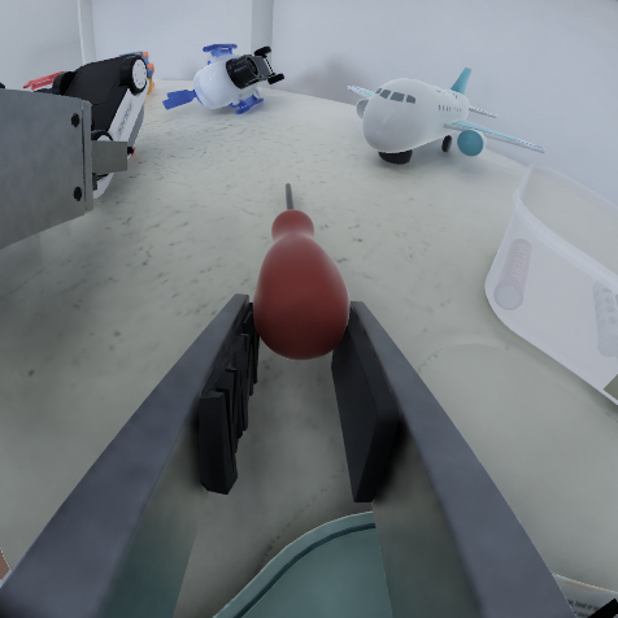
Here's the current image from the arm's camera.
Distance of pixel [107, 486] from the lens (inches)? Roughly is fine. Just the number.

1

How far does pixel [13, 147] lie from the point of view of this shot (inches)? Roughly is fine. Just the number.

2

I want to know how far pixel [107, 486] is from the red handled screwdriver at [296, 299]. Use inches. Roughly is fine. Just the number.

2

depth from camera for pixel [47, 203]
Use inches. Roughly is fine. Just the number.

3

Determine the distance from pixel [225, 320] to pixel [47, 203]. Use inches. Roughly is fine. Just the number.

3

is pixel [225, 320] nearer to camera compared to pixel [140, 562]

nope

